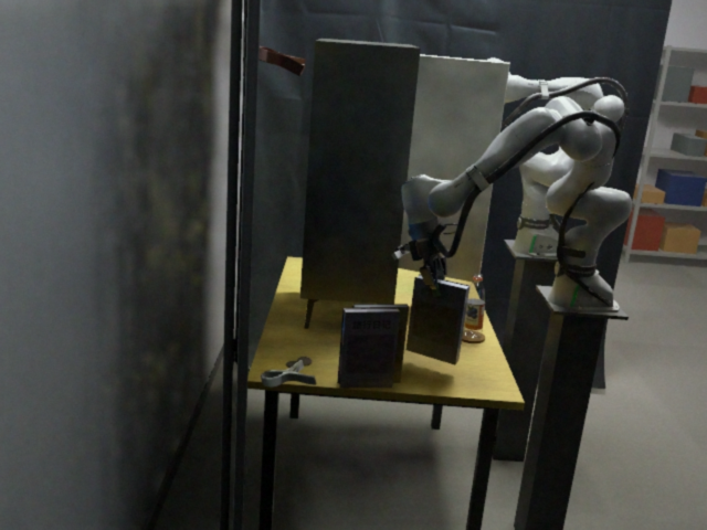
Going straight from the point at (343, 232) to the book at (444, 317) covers 0.44 meters.
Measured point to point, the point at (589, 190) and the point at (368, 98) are 0.72 meters apart.
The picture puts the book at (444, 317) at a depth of 2.19 meters.
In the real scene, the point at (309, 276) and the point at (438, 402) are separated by 0.61 meters, point to point.
